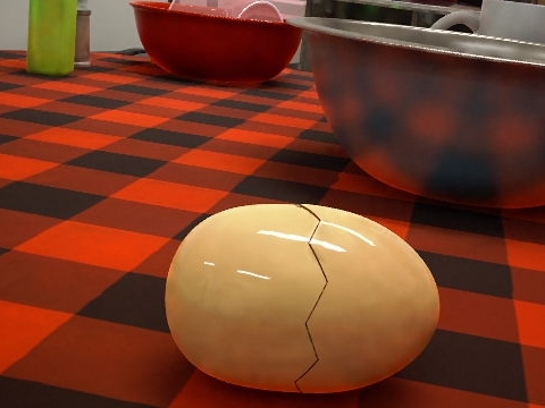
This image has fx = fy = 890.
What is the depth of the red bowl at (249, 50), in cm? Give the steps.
True span ≈ 13.5 cm
Opposite edges: (138, 34), (292, 56)
Span in the image = √((292 - 138)² + (56 - 34)²) = 156 px
Distance = focal length · true span / span in the image = 890 · 13.5 / 156 = 77.0 cm
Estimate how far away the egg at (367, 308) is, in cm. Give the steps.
True span ≈ 3.8 cm
Opposite edges: (366, 386), (370, 219)
Span in the image = √((370 - 366)² + (386 - 219)²) = 167 px
Distance = focal length · true span / span in the image = 890 · 3.8 / 167 = 20.3 cm
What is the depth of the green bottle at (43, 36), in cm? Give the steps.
True span ≈ 3.8 cm
Opposite edges: (27, 36), (74, 38)
Span in the image = √((74 - 27)² + (38 - 36)²) = 47 px
Distance = focal length · true span / span in the image = 890 · 3.8 / 47 = 72.0 cm
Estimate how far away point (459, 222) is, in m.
0.397
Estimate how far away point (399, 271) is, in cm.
20.0
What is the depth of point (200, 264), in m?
0.195
